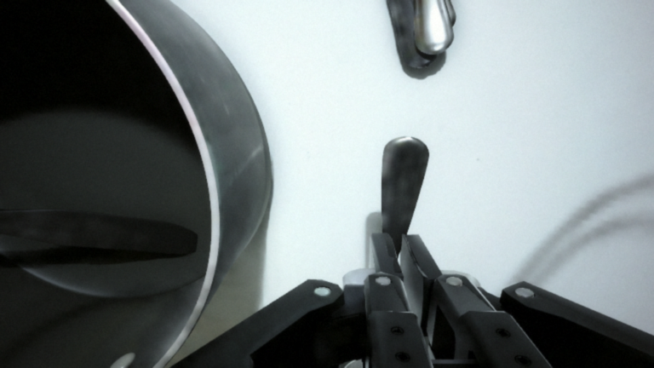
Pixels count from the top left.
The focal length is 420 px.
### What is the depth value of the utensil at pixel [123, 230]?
roughly 21.4 centimetres

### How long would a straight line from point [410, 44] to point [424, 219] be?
roughly 9.8 centimetres

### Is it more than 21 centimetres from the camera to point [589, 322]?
no

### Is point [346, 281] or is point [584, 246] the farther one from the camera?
point [584, 246]

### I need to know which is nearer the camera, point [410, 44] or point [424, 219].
point [410, 44]

